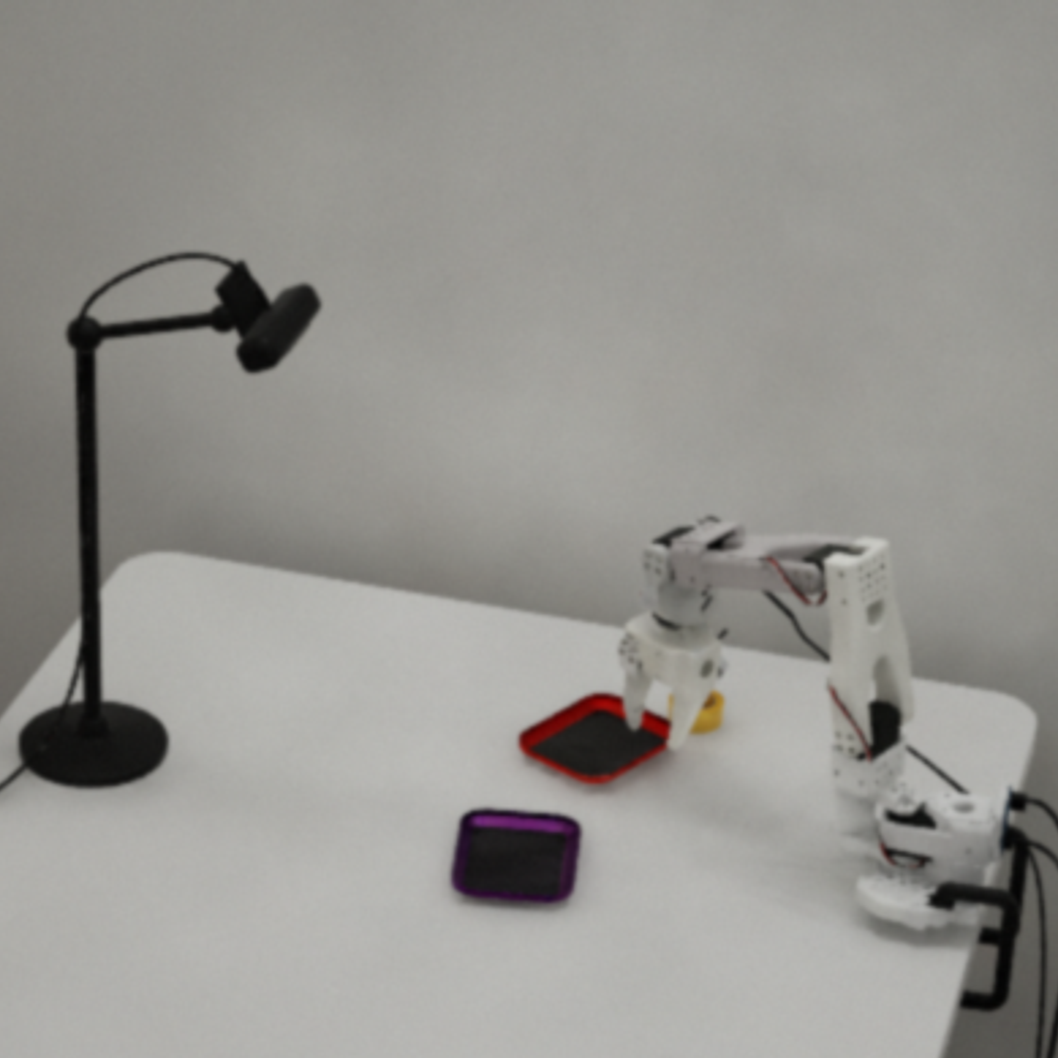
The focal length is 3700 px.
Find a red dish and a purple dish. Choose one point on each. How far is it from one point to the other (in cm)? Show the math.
Red dish: pixel (583, 732), depth ≈ 280.2 cm
Purple dish: pixel (534, 847), depth ≈ 266.2 cm
Offset across the image ≈ 8.5 cm
Depth offset = 280.2 - 266.2 = 14.0 cm
Distance = sqrt(offset across the image^2 + depth offset^2) = sqrt(8.5^2 + 14.0^2) = 16.4 cm
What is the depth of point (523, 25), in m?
2.772
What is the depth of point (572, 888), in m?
2.603
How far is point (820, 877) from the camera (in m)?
2.655
